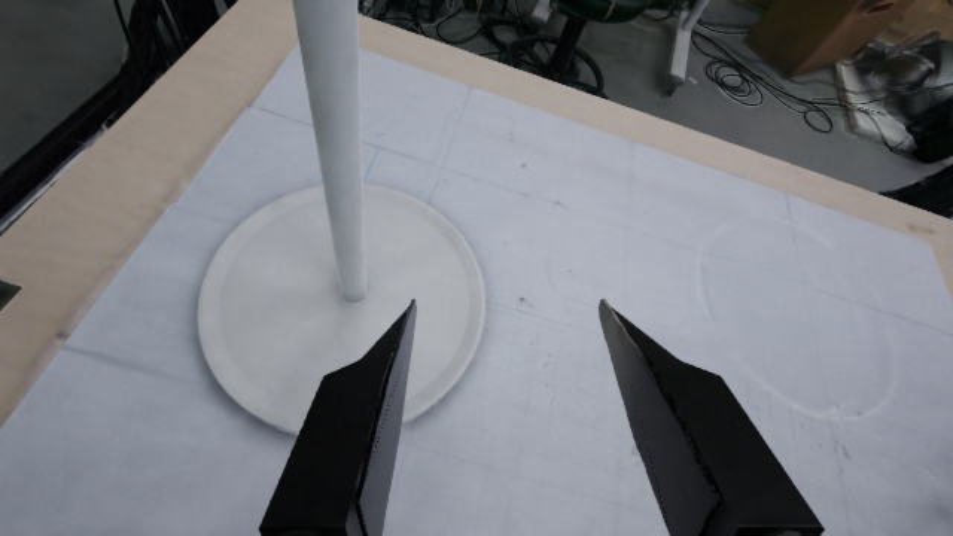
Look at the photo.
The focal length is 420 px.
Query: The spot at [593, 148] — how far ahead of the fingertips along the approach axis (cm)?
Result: 38.7 cm in the pointing direction.
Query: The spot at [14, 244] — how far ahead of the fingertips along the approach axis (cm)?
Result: 19.3 cm in the pointing direction.
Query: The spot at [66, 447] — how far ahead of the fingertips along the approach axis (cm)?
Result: 7.2 cm in the pointing direction.
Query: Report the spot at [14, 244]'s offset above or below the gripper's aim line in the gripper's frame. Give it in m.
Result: The TCP, moving up or down in gripper coordinates to center on the spot at [14, 244], needs to go 0.084 m down.
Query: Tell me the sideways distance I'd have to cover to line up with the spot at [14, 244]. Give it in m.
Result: Looks like 0.359 m to the left.
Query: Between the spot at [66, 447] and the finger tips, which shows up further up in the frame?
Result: In the frame, the finger tips appear further up.
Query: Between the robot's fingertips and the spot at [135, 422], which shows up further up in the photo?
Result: In the photo, the robot's fingertips appear further up.
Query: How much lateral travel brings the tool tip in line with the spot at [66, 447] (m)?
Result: 0.254 m to the left, roughly.
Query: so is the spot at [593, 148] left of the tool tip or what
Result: No.
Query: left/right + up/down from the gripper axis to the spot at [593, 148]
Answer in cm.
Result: It's 12.4 cm to the right and 6.4 cm down in the gripper's frame.
